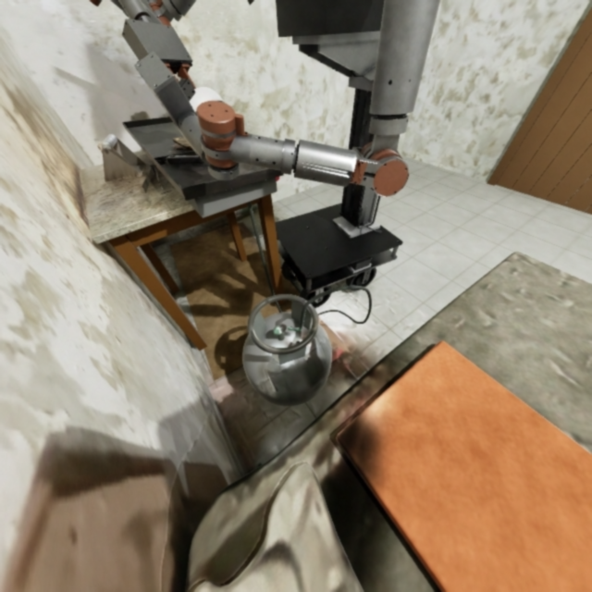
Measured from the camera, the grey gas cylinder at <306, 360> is 0.762 m away.
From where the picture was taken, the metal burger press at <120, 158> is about 0.778 m away.
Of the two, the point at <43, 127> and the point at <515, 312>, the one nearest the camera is the point at <515, 312>.
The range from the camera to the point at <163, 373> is 0.577 m.
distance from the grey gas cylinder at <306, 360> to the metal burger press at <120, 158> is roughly 0.961 m
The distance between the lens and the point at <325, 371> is 0.799 m.
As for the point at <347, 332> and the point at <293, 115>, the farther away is the point at <293, 115>.
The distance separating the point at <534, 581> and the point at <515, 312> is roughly 0.301 m.
